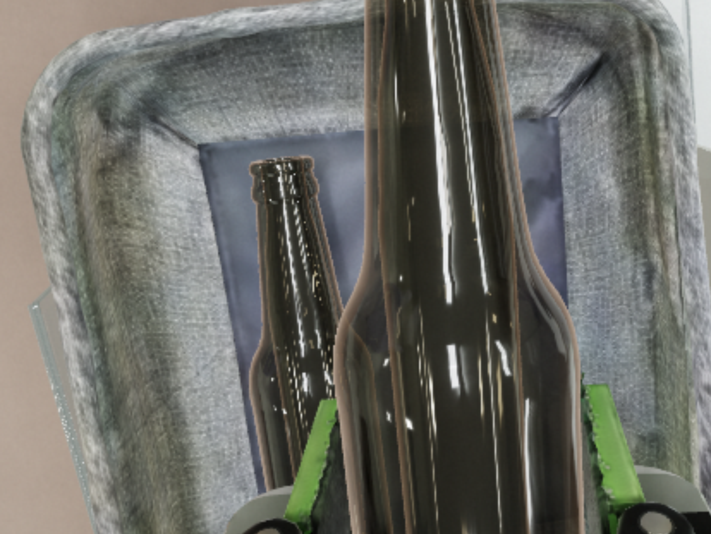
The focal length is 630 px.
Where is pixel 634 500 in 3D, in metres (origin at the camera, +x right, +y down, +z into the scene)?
(0.049, 0.040, 0.106)

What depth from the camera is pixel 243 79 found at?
264 millimetres

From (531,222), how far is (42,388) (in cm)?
24.4

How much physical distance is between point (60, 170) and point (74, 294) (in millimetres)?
42

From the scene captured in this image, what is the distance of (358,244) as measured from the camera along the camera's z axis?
0.289 metres

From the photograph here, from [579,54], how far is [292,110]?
0.124 meters

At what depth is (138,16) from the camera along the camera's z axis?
276 millimetres

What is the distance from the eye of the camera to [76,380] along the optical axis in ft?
0.746

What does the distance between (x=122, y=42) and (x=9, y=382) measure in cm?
19.3

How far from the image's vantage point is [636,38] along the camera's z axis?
236mm

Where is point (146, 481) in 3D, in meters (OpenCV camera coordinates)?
(-0.082, 0.086, 0.275)

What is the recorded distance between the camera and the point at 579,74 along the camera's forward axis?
0.252 metres

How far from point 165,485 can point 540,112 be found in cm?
23.6

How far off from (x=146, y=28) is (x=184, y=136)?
75 mm

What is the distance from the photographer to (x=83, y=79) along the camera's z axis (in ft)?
0.727

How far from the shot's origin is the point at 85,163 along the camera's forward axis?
248 mm

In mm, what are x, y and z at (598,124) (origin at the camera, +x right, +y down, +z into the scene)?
(105, -62, 254)

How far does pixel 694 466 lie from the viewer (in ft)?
0.750
